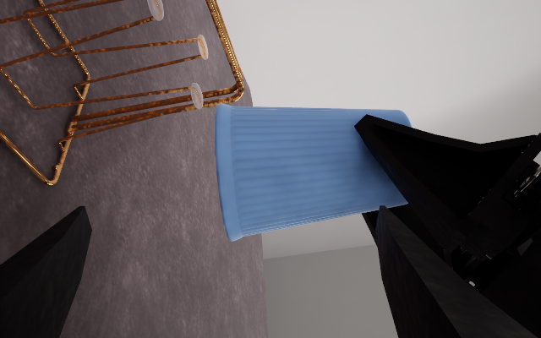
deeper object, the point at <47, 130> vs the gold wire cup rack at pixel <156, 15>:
The point at <47, 130>
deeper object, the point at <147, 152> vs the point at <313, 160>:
The point at <147, 152>
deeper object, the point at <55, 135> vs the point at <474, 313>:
The point at <55, 135>
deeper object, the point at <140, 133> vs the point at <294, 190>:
The point at <140, 133>
